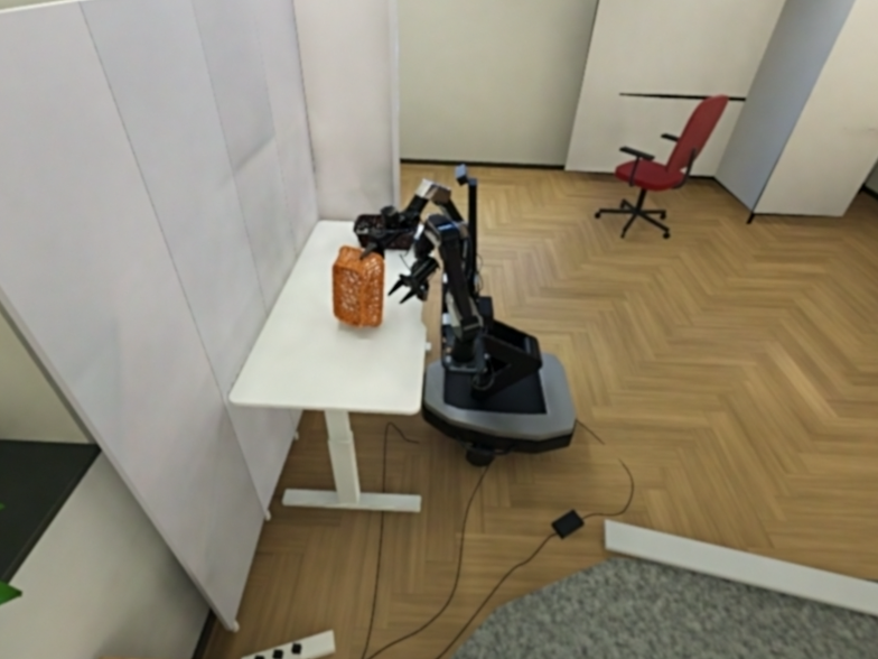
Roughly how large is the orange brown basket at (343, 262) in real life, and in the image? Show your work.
Physical size ≈ 28.5 cm
Edges: (358, 247), (358, 327)
Size in the image = 327 - 247 = 80 px
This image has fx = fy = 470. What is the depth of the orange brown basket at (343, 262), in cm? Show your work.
Depth = focal length · physical size / size in the image = 470 · 28.5 / 80 = 167.4 cm
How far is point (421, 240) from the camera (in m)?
1.651
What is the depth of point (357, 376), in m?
1.562
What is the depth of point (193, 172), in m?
1.228
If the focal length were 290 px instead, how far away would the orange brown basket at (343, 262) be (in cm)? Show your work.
Depth = focal length · physical size / size in the image = 290 · 28.5 / 80 = 103.3 cm
